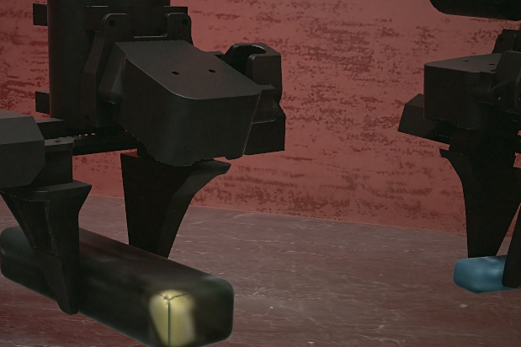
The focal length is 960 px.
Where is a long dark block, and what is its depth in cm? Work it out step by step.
Location: (125, 273)
Endpoints: (80, 275), (233, 330)
Apparent span = √((233 - 80)² + (330 - 275)²) = 163 px
Physical span ≈ 7.8 cm
Depth = focal length · physical span / apparent span = 960 · 7.8 / 163 = 45.9 cm
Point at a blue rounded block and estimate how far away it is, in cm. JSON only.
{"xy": [475, 271], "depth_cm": 56.4}
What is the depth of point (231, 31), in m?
1.104
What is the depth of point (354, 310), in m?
0.789
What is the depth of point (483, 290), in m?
0.567
